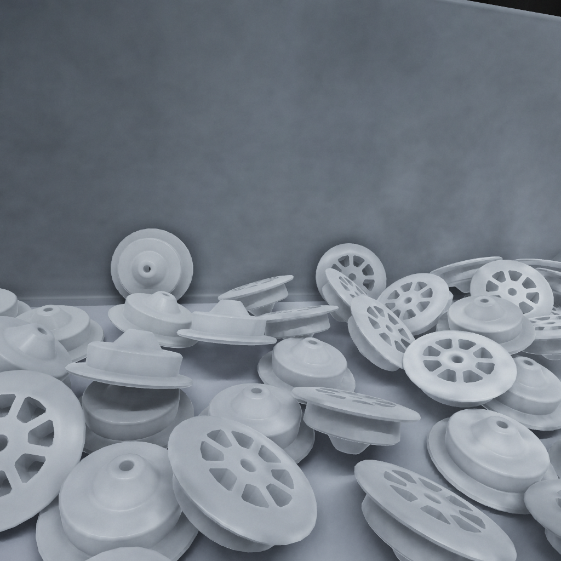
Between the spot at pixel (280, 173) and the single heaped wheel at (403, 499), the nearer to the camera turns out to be the single heaped wheel at (403, 499).
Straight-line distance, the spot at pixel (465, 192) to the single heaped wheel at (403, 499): 0.14m.
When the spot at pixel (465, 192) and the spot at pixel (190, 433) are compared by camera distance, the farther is the spot at pixel (465, 192).
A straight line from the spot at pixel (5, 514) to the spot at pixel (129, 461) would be 0.02m long.
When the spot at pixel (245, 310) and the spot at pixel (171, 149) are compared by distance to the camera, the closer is the spot at pixel (245, 310).
